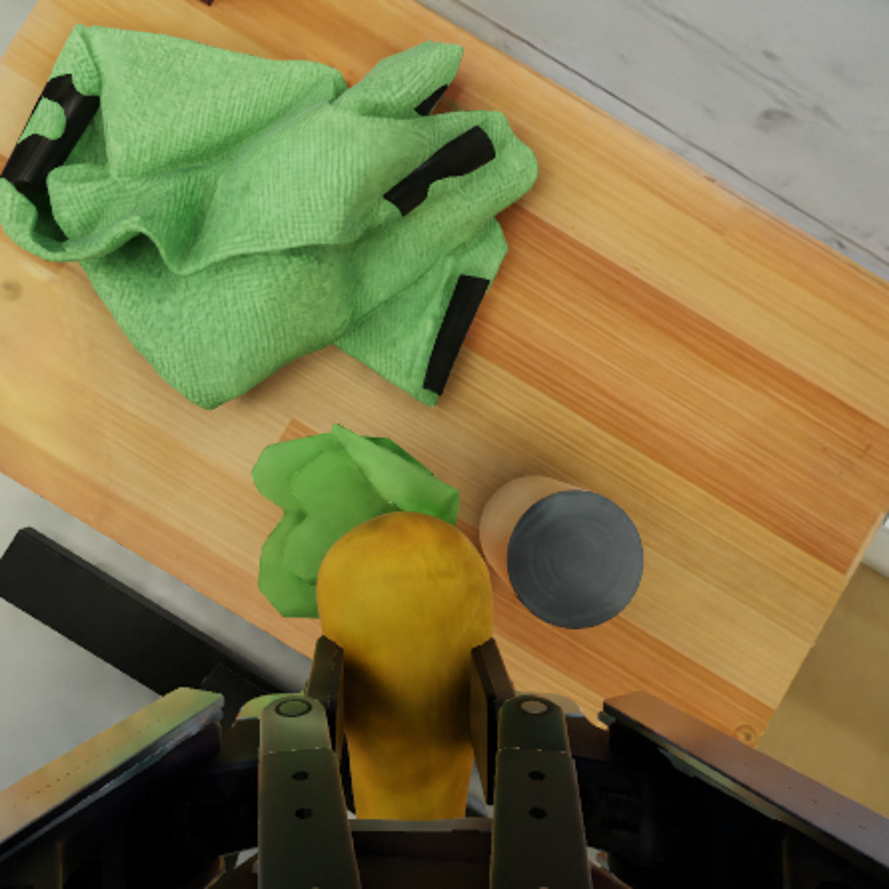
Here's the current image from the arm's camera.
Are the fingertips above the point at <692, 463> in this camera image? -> No.
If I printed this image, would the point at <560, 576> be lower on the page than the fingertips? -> No.
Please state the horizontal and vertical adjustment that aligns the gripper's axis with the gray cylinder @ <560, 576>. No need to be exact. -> Right 2 in; up 0 in.
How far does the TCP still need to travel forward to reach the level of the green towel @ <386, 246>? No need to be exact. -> Approximately 4 in.
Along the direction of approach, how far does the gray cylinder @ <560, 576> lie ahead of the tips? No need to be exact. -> Approximately 2 in.
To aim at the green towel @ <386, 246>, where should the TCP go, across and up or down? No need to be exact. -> Left 0 in; up 5 in.
